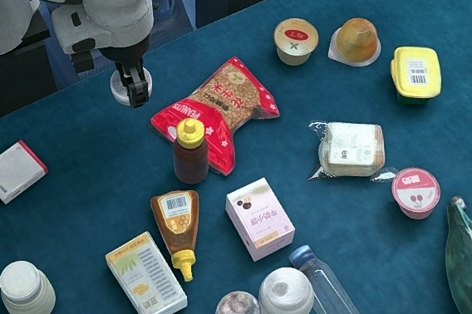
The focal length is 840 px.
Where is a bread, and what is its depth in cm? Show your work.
Pixel: (362, 152)
Edges: (352, 175), (353, 123)
Span in the image = sqrt((353 - 352)^2 + (175 - 123)^2) = 52 px
Actual span: about 8.4 cm
Depth = focal length * actual span / span in the image = 840 * 8.4 / 52 = 135.7 cm
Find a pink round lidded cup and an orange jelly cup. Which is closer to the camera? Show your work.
Pink round lidded cup: at (420, 193), depth: about 127.8 cm
Orange jelly cup: at (361, 46), depth: about 142.6 cm
Comparison: 127.8 < 142.6
Closer to the camera: pink round lidded cup
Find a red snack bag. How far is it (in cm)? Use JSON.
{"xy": [240, 97], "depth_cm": 137.0}
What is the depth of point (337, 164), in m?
1.313
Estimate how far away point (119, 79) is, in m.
1.269
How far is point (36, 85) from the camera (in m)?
1.519
